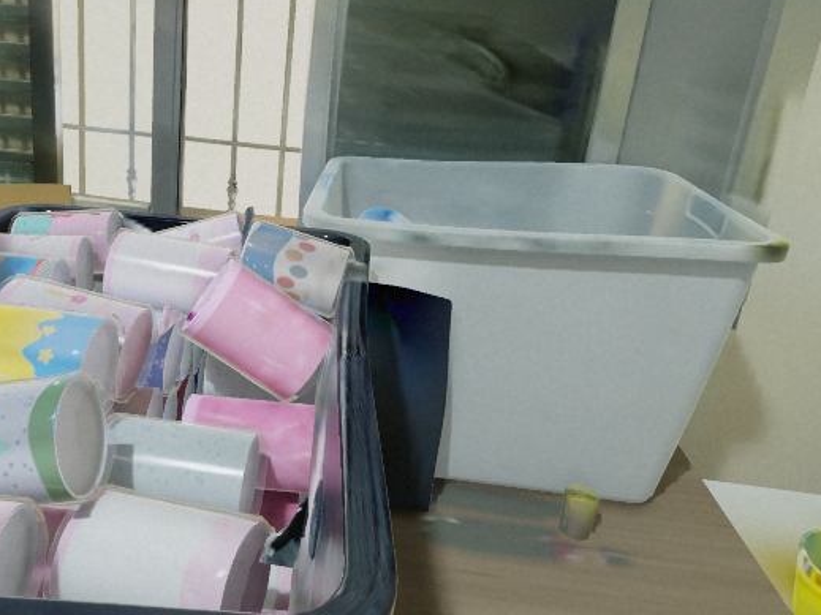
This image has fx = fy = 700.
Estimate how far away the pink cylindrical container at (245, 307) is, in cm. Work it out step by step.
True size ≈ 7.1 cm
Edges: (235, 370), (286, 294)
Size in pixels = √((286 − 235)² + (370 − 294)²) = 92 px
Distance from the camera = focal length × true size ÷ size in pixels = 700 × 7.1 ÷ 92 = 54.0 cm
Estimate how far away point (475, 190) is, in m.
1.225
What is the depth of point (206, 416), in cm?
53.1
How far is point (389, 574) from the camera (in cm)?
32.1
